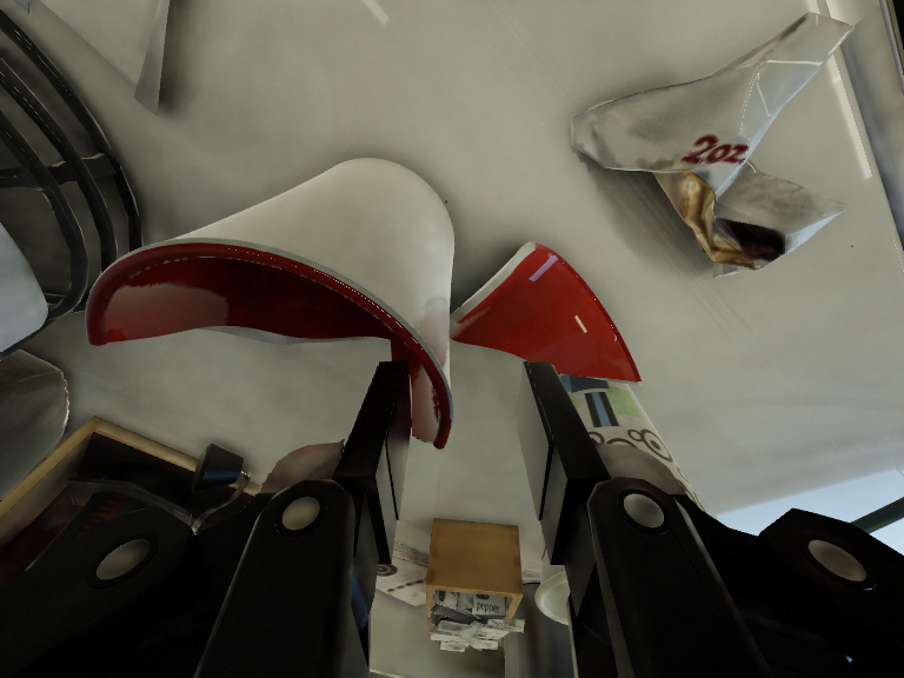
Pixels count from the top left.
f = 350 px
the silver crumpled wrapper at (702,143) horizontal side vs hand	Right
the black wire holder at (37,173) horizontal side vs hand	Left
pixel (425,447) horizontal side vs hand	Left
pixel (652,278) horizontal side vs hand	Right
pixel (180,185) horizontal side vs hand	Left
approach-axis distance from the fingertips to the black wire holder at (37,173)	0.08 m
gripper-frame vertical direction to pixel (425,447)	Down
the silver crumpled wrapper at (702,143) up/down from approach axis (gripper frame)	0.06 m up
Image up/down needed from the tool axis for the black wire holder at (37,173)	Up
